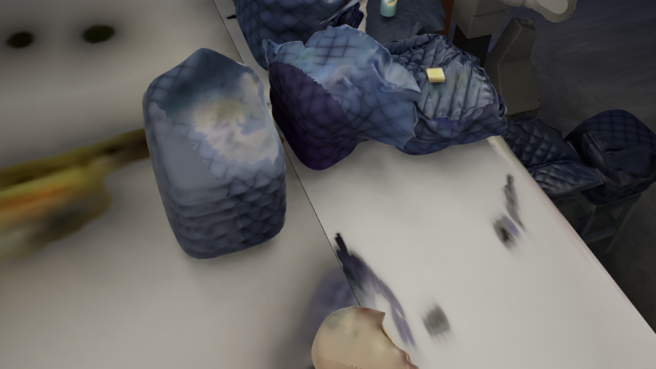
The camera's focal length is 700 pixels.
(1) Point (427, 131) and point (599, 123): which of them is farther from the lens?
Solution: Point (599, 123).
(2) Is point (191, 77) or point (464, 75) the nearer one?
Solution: Point (191, 77).
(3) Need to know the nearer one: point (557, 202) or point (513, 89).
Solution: Point (557, 202).
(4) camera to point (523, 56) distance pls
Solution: About 10.5 ft.
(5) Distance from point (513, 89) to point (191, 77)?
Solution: About 5.7 ft.
